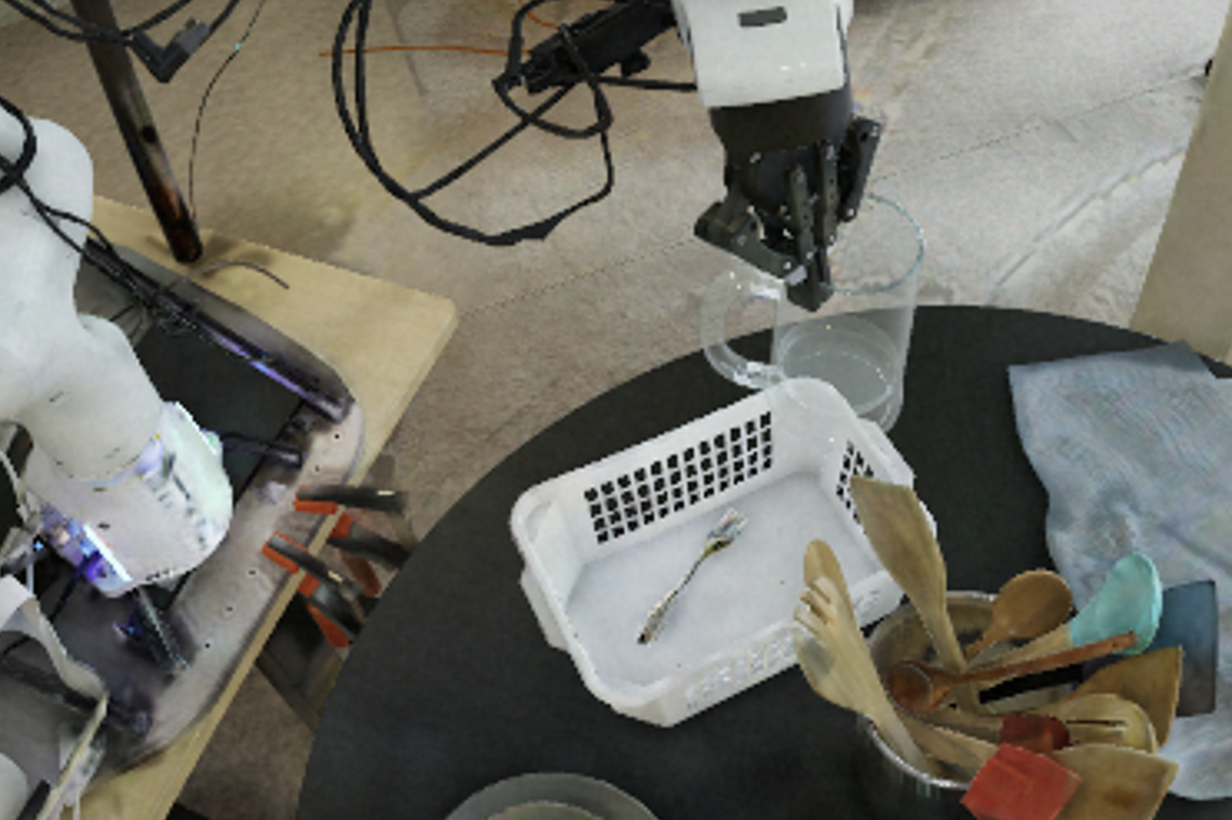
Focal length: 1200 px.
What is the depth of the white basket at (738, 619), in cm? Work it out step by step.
Real span ~ 29.8 cm
Edges: (544, 634), (899, 457)
Span in pixels = sqrt((899 - 544)**2 + (634 - 457)**2) = 397 px
Depth = focal length * real span / span in pixels = 1200 * 29.8 / 397 = 90.1 cm
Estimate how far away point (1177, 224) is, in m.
1.70
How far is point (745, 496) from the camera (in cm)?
101.1
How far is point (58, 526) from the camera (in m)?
0.91
